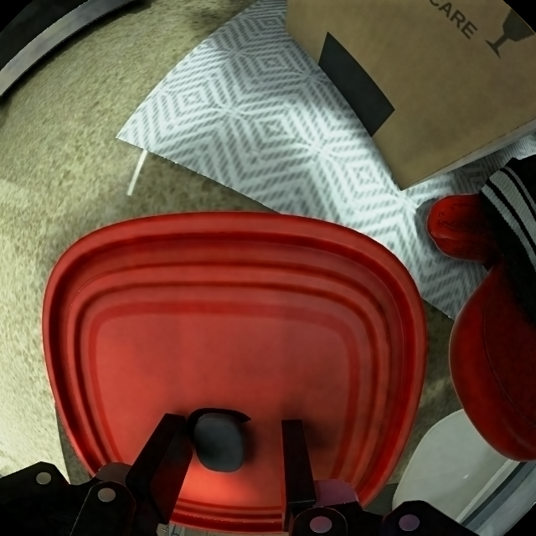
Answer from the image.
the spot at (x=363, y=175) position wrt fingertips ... 0.074 metres to the right, then 0.122 metres up, then 0.072 metres forward
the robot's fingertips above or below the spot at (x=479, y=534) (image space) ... Above
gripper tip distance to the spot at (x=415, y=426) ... 0.153 metres
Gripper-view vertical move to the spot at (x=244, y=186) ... Up
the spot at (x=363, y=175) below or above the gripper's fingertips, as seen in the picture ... Above
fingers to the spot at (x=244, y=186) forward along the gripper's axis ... 0.070 metres
